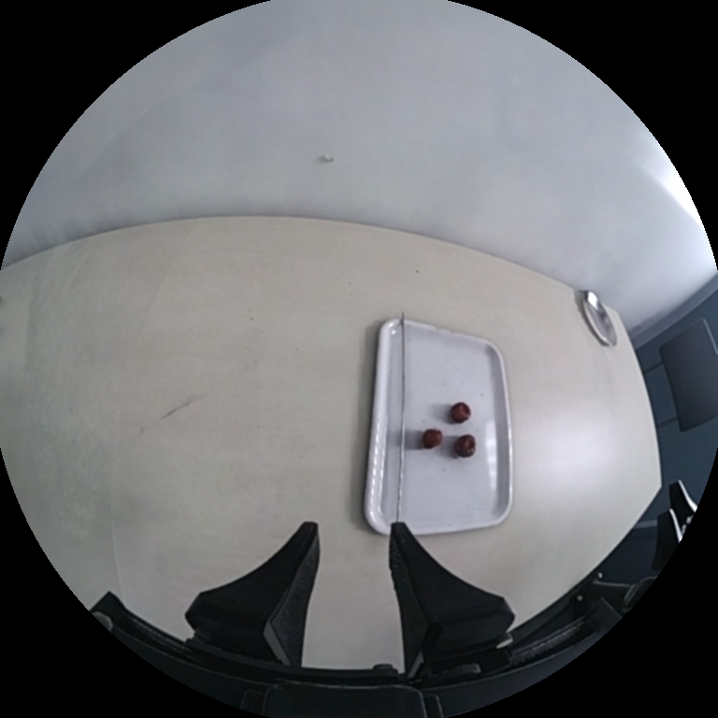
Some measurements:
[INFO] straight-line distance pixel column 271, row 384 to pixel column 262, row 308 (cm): 10.4
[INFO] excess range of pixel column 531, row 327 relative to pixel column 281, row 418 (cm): 15.5
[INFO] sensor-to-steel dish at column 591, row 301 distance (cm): 55.7
